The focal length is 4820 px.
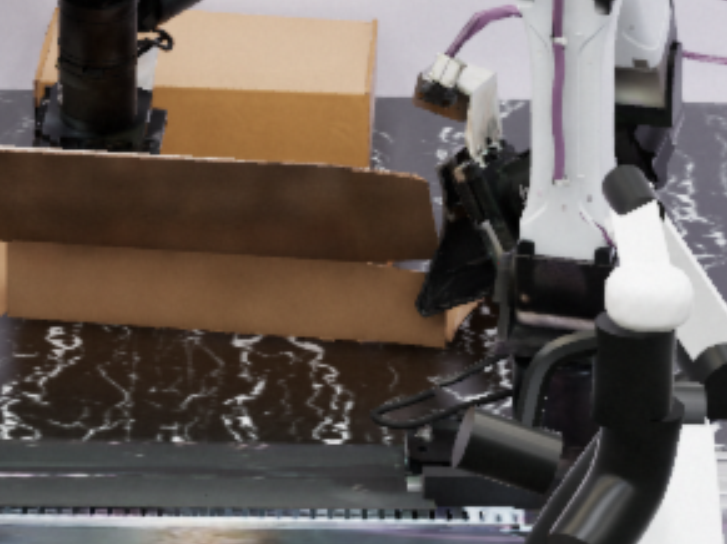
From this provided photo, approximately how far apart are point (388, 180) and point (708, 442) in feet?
2.57

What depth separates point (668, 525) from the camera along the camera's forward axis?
2.44m

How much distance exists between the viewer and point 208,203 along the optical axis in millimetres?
3310

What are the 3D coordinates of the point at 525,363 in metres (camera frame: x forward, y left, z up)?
(3.165, -0.107, -0.060)

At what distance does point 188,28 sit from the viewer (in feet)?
12.63

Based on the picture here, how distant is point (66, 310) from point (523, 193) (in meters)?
0.35

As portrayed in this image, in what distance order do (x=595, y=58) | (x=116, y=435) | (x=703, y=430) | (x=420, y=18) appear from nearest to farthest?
1. (x=703, y=430)
2. (x=595, y=58)
3. (x=116, y=435)
4. (x=420, y=18)

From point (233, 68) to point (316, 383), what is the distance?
1.595ft

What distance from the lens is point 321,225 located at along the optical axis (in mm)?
3330

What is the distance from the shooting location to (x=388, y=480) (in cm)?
318.1

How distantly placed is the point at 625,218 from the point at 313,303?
36.80 inches

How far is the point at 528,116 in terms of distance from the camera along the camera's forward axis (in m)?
3.87

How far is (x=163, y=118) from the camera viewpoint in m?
3.56

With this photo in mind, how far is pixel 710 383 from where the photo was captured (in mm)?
2528

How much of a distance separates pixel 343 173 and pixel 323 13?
0.72 m

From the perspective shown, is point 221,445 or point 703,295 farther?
point 221,445

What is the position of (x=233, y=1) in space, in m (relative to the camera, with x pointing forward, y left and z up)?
(3.927, 0.106, 0.221)

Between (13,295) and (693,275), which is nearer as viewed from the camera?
(693,275)

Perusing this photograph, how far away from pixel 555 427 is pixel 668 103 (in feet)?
0.83

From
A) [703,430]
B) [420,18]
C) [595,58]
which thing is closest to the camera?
[703,430]

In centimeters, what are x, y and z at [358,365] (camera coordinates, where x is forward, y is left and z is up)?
(337.7, 0.4, -6.6)

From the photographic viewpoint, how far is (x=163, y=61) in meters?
3.77

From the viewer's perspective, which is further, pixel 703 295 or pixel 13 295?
pixel 13 295
